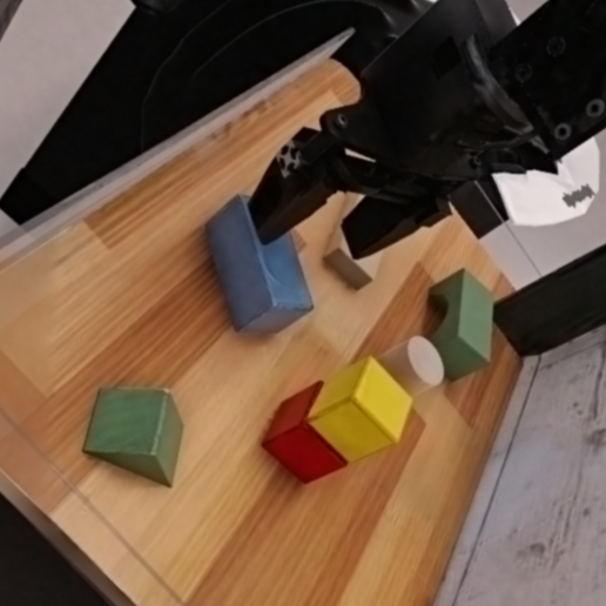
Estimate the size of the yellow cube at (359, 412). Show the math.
Physical size ≈ 3.9 cm
Edges: (329, 443), (393, 379)
Size in pixels = √((393 − 329)² + (443 − 379)²) = 91 px
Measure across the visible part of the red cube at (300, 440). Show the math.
Physical size ≈ 4.0 cm
Edges: (287, 398), (313, 481)
Size in pixels = √((313 − 287)² + (481 − 398)²) = 87 px
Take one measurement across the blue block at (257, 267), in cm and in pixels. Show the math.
Physical size ≈ 6.8 cm
Edges: (234, 195), (278, 332)
Size in pixels = √((278 − 234)² + (332 − 195)²) = 144 px
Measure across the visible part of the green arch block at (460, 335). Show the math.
Physical size ≈ 6.9 cm
Edges: (460, 268), (460, 378)
Size in pixels = 378 − 268 = 110 px
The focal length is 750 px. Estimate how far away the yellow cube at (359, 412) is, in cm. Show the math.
Distance = focal length × physical size / size in pixels = 750 × 3.9 / 91 = 32.1 cm
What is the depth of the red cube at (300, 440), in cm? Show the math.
Distance = focal length × physical size / size in pixels = 750 × 4.0 / 87 = 34.5 cm
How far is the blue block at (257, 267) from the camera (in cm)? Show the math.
Distance = focal length × physical size / size in pixels = 750 × 6.8 / 144 = 35.4 cm
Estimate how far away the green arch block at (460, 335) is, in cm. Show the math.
Distance = focal length × physical size / size in pixels = 750 × 6.9 / 110 = 47.0 cm
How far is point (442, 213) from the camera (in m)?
0.332
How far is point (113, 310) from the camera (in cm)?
31.5
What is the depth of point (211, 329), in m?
0.347
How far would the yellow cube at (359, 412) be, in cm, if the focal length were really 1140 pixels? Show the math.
Distance = focal length × physical size / size in pixels = 1140 × 3.9 / 91 = 48.9 cm
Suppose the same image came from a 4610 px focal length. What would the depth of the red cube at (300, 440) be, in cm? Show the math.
Distance = focal length × physical size / size in pixels = 4610 × 4.0 / 87 = 212.0 cm
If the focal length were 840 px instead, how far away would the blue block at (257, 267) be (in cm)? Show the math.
Distance = focal length × physical size / size in pixels = 840 × 6.8 / 144 = 39.7 cm
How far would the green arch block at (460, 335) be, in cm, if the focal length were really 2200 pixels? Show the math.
Distance = focal length × physical size / size in pixels = 2200 × 6.9 / 110 = 138.0 cm
